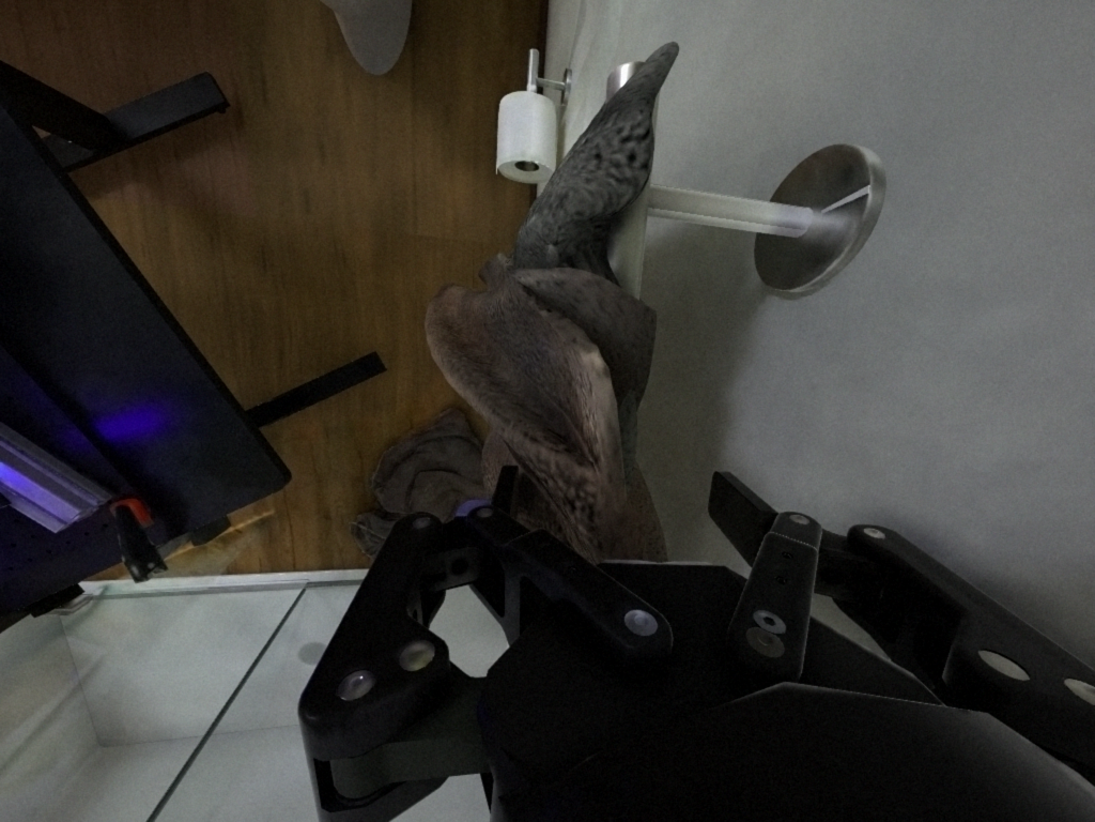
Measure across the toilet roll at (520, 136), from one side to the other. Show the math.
Physical size ≈ 10.8 cm
Edge pixels: (497, 135), (557, 138)
Size in pixels = √((557 - 497)² + (138 - 135)²) = 60 px
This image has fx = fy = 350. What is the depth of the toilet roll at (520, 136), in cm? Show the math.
Distance from the camera = focal length × physical size / size in pixels = 350 × 10.8 / 60 = 63.0 cm
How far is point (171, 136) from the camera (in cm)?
94.8
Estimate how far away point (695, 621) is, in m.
0.076
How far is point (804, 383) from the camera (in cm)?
15.1
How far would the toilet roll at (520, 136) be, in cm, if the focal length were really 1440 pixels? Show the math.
Distance from the camera = focal length × physical size / size in pixels = 1440 × 10.8 / 60 = 259.2 cm
